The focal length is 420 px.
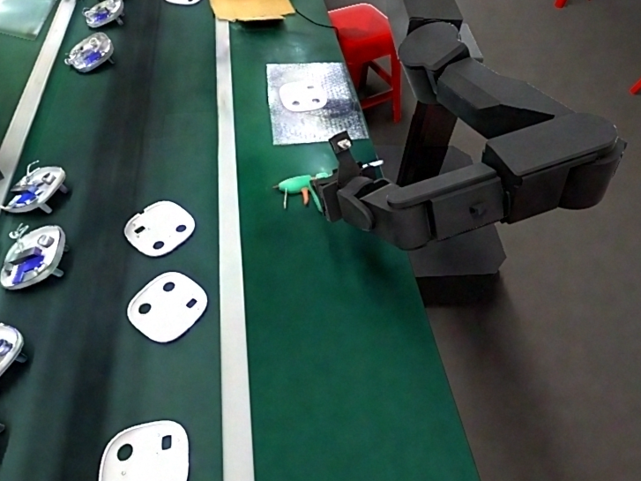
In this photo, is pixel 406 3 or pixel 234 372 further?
pixel 406 3

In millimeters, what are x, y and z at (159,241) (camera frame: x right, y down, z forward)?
(-298, -1, 814)

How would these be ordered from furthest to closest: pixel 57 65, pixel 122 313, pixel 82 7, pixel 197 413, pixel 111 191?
pixel 82 7
pixel 57 65
pixel 111 191
pixel 122 313
pixel 197 413

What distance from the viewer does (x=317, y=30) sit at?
47.62 inches

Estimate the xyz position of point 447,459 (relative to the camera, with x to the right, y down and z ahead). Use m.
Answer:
(0.184, 0.309, 0.600)

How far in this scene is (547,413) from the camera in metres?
1.341

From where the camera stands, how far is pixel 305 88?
1037 mm

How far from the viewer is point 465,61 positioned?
718 millimetres

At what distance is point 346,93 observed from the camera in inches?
41.16

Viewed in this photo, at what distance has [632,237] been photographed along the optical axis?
5.673 feet

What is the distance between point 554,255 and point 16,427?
1.753 meters

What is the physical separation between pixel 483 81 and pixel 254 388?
24.19 inches

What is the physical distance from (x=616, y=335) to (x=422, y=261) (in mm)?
822

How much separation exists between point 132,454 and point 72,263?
13.93 inches

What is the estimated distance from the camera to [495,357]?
144.0cm

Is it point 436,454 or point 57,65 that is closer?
point 436,454

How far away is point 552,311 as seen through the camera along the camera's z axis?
1.535 m

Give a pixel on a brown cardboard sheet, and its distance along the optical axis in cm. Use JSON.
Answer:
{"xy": [250, 10], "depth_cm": 124.9}
